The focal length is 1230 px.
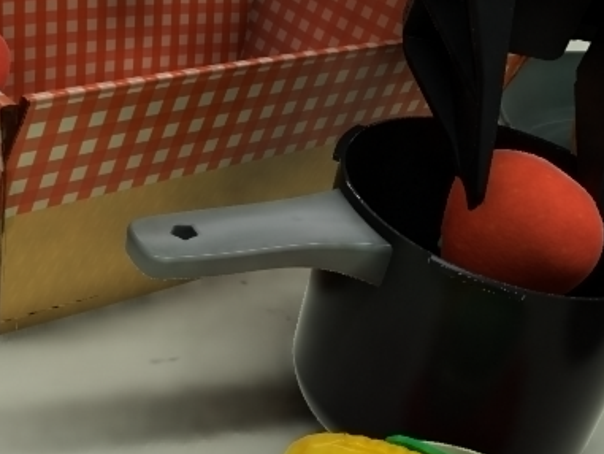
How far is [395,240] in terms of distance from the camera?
360mm

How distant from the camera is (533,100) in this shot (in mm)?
668

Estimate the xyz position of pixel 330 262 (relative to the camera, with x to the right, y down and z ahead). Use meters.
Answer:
(0.008, 0.010, 0.359)

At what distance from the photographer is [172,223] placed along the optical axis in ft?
1.136

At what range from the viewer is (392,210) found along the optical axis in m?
0.453

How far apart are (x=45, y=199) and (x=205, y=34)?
24.1cm

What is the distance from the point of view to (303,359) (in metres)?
0.409

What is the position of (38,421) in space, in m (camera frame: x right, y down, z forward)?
(-0.080, 0.059, 0.385)

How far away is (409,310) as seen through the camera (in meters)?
0.364

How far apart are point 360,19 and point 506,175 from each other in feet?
0.683

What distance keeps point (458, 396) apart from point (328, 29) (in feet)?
0.867

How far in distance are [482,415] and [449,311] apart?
0.037 meters

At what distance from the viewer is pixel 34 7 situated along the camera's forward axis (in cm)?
53.3

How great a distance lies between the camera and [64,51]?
0.550 m

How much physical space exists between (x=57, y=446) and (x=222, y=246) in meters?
0.087

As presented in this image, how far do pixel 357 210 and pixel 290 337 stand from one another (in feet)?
0.310

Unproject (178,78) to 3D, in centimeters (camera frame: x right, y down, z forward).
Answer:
(-3.8, -4.6, 38.0)

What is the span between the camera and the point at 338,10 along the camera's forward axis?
0.583 meters
